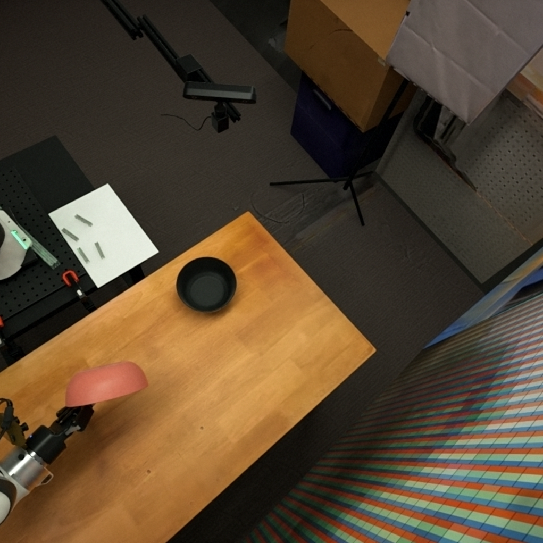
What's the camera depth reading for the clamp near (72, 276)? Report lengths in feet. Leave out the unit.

4.1

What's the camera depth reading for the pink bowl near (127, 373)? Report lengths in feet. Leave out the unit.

3.0

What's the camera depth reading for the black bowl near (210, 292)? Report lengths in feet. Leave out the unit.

4.3

